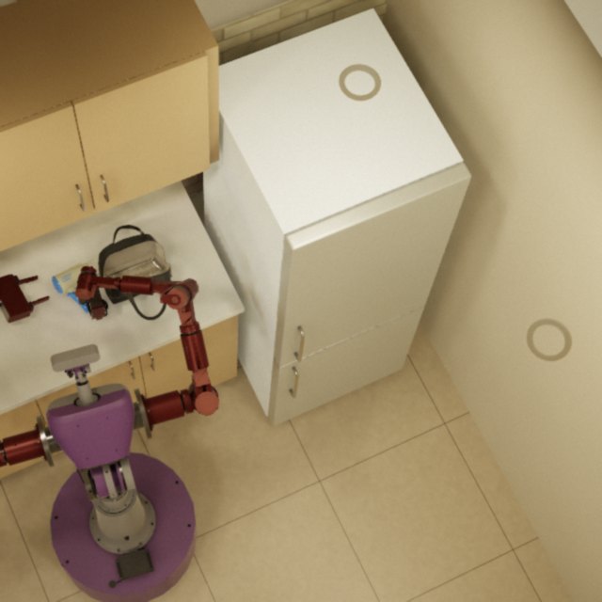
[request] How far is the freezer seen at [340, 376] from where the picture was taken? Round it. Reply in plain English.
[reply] I'd say 5.2 metres.
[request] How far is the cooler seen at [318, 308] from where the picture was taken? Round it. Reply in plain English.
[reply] I'd say 4.4 metres.
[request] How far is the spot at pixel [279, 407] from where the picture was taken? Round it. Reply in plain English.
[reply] I'd say 5.2 metres.
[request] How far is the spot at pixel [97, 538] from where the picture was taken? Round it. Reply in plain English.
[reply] I'd say 4.9 metres.
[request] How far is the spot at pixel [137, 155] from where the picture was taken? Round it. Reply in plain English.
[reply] I'd say 3.9 metres.
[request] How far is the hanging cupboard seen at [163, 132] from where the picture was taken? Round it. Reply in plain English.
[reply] I'd say 3.8 metres.
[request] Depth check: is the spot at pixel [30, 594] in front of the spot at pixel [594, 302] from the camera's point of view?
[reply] no
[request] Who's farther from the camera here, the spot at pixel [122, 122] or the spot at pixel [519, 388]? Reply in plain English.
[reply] The spot at pixel [519, 388] lies farther out.
